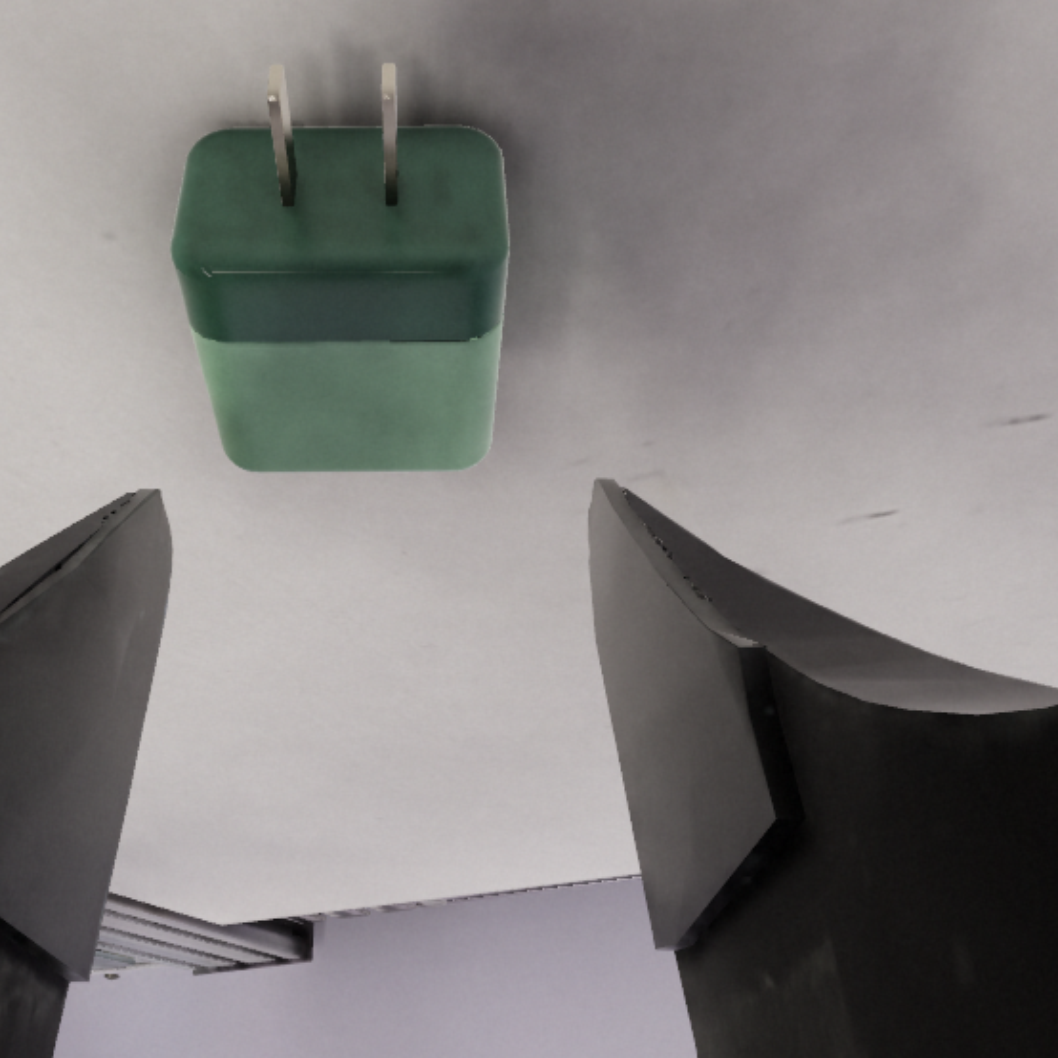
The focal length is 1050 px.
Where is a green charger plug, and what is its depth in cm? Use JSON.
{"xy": [394, 361], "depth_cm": 13.7}
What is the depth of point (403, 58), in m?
0.13
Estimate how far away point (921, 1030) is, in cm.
6.1
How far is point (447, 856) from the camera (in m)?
0.45
